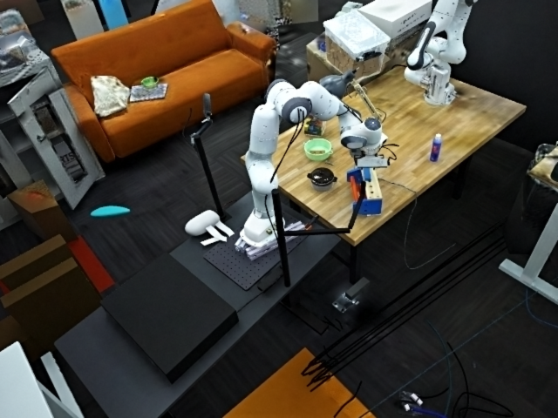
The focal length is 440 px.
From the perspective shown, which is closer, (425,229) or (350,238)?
(350,238)

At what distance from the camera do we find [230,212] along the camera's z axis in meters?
2.283

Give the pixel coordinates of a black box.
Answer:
[171,315]

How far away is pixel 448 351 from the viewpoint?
2448 mm

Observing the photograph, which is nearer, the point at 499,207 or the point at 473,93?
the point at 473,93

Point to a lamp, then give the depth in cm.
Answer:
(337, 90), 222.4 cm

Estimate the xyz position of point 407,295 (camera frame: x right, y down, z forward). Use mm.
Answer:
(791, 534, 2720)

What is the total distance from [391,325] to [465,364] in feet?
1.408

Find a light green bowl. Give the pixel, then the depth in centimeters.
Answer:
(321, 146), 259.6 centimeters

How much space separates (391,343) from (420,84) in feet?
4.877

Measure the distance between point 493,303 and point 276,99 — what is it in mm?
1884

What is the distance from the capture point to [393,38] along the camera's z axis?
10.479ft

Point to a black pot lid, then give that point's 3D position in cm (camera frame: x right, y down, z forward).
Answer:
[324,176], at (23.8, -17.0, 230.0)

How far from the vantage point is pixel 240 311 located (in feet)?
6.128

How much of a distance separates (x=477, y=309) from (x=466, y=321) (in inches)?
4.44

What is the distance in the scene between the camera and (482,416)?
7.206 feet

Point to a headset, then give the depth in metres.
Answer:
(201, 223), 2.146 metres

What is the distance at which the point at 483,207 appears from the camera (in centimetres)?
317.2

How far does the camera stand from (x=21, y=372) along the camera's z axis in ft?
5.776

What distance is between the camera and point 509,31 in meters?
3.157

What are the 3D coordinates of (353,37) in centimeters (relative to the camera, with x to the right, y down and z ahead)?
(48.1, -111.0, 285.0)

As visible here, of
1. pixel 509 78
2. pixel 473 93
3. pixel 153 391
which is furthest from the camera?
pixel 509 78
